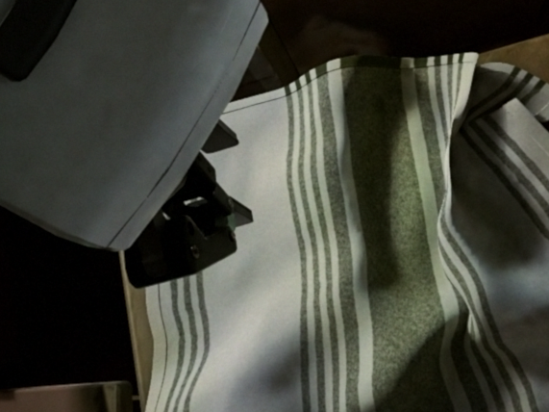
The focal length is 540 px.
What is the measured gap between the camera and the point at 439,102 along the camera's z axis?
43.8 cm

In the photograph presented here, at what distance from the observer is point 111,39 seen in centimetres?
10.8

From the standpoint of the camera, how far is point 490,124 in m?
0.418

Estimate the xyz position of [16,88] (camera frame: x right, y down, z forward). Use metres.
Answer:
(-0.047, -0.022, 0.108)

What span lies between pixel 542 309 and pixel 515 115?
0.507 feet

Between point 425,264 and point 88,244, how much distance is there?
0.339m

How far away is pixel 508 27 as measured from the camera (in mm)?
1216

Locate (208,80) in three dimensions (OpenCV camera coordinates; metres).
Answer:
(-0.013, -0.025, 0.110)

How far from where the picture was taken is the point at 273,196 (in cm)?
45.4

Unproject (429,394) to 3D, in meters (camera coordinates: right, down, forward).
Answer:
(0.114, 0.138, 0.382)

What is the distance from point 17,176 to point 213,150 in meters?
0.226

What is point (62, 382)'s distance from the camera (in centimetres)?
151.1

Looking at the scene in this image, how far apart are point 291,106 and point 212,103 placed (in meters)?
0.364

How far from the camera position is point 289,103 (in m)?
0.474

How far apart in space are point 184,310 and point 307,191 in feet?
0.473

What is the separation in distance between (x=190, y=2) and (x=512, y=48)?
0.402 m

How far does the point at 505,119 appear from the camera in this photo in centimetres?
41.2

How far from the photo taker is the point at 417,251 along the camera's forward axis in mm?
413
